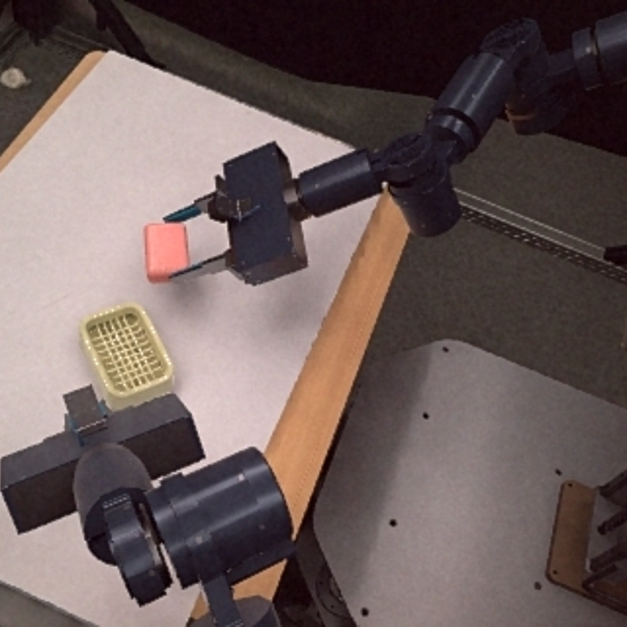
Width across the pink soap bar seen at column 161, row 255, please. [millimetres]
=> around 53 mm
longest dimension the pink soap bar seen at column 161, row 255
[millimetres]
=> around 78 mm
